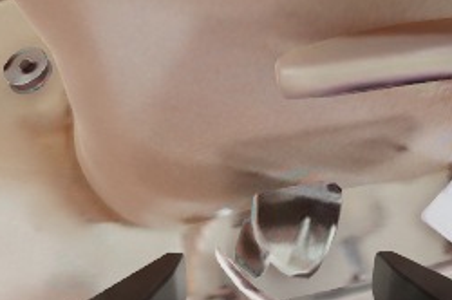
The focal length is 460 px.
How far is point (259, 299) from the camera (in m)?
0.134
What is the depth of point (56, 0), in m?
0.076
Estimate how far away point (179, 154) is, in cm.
12.1
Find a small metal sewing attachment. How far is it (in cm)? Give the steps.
Location: (310, 217)
Endpoints: (242, 292), (325, 180)
Size in the image = sqrt((325 - 242)^2 + (292 - 180)^2) = 139 px
Actual size: about 4.6 cm
Depth = focal length * actual size / size in the image = 460 * 4.6 / 139 = 15.2 cm
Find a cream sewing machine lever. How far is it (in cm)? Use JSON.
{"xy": [376, 64], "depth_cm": 7.3}
